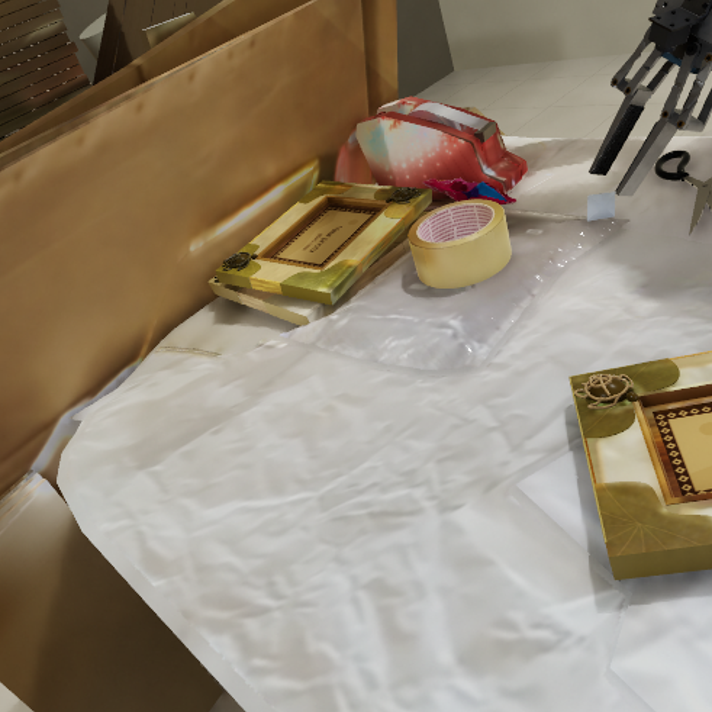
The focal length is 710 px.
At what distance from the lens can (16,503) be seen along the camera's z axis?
30.27 inches

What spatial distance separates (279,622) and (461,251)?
37.1 centimetres

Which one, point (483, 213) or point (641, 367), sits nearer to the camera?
point (641, 367)

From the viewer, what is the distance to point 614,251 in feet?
2.249

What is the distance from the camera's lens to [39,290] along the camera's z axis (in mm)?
702

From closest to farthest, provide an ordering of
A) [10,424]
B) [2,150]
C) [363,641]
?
[363,641] < [2,150] < [10,424]

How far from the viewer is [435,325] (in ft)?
2.092

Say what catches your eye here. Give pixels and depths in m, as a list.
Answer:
- packing tape roll (450, 248): 0.658 m
- black handled scissors (702, 199): 0.692 m
- brown cardboard (380, 65): 0.943 m

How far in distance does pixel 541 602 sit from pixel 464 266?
34.6 centimetres

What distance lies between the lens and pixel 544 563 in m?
0.425

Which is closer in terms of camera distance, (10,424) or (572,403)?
(572,403)

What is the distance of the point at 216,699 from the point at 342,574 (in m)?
0.688

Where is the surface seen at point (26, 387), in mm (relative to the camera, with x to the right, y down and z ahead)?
(-350, 34, 748)

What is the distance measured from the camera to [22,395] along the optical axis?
2.454 feet

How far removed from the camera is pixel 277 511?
53.4 centimetres

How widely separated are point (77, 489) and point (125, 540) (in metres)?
0.106

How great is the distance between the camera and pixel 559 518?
445 millimetres

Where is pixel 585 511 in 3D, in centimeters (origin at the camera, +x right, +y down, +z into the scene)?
(14.4, 9.7, 44.3)
